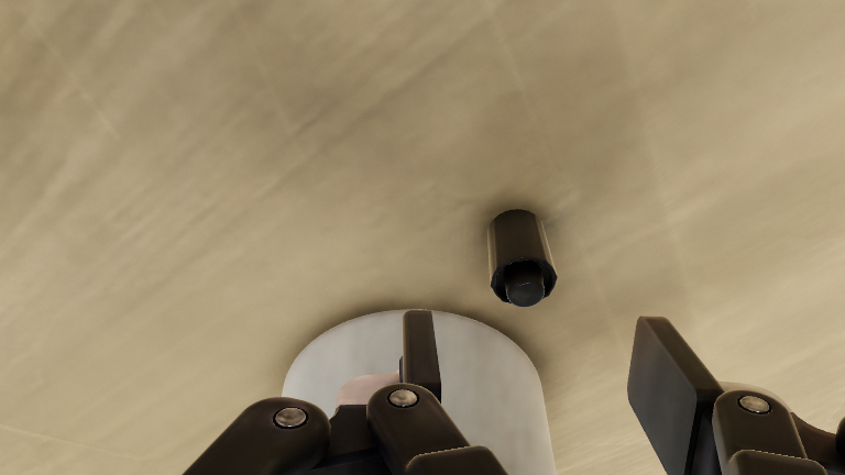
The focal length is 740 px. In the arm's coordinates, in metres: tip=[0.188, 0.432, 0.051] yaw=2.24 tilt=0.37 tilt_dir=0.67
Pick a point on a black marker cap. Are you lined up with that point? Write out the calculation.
Black marker cap: at (515, 244)
Spot straight below the gripper: (516, 258)
Offset right in the image ≈ 0.000 m
Offset up in the image ≈ 0.002 m
Image right, in the arm's axes = (cos(yaw), sin(yaw)) = (cos(2.24), sin(2.24)) = (-0.620, 0.784)
Image up, in the arm's axes = (-sin(yaw), cos(yaw)) = (-0.784, -0.620)
Move = offset right × image right + offset up × image up = 0.000 × (-0.620, 0.784) + 0.002 × (-0.784, -0.620) = (-0.002, -0.001) m
New position = tip + move = (0.188, 0.432) + (-0.002, -0.001) = (0.186, 0.431) m
Length of the move = √((-0.002)² + (-0.001)²) = 0.002 m
Lined up (within 0.02 m)? 0.002 < 0.02, so yes
